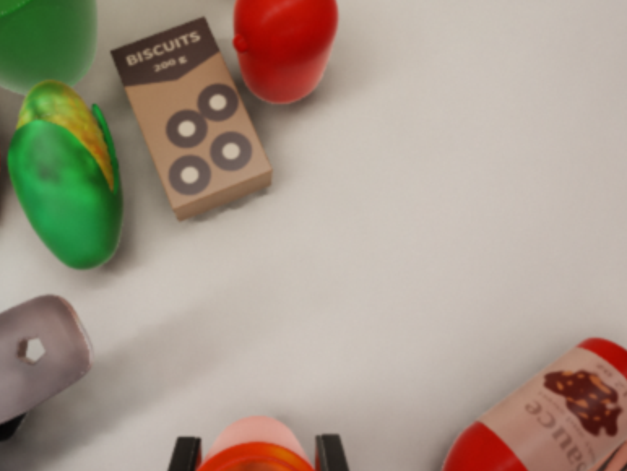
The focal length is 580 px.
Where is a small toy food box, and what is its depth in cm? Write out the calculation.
Location: (190, 109)
Opposite edges: (159, 32), (227, 202)
Span in pixels = √((227 − 159)² + (202 − 32)²) = 183 px
Physical span ≈ 7.8 cm
Distance from the camera = focal length × physical span / span in pixels = 580 × 7.8 / 183 = 24.7 cm
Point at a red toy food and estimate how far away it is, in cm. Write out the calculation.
Location: (280, 49)
Opposite edges: (234, 32), (337, 32)
Span in pixels = 337 − 234 = 103 px
Physical span ≈ 3.8 cm
Distance from the camera = focal length × physical span / span in pixels = 580 × 3.8 / 103 = 21.4 cm
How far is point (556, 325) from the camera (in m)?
0.238
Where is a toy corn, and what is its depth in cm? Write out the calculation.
Location: (85, 198)
Opposite edges: (42, 81), (89, 269)
Span in pixels = √((89 − 42)² + (269 − 81)²) = 194 px
Physical span ≈ 7.6 cm
Distance from the camera = focal length × physical span / span in pixels = 580 × 7.6 / 194 = 22.7 cm
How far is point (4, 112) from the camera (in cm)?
26.2
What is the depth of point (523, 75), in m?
0.266
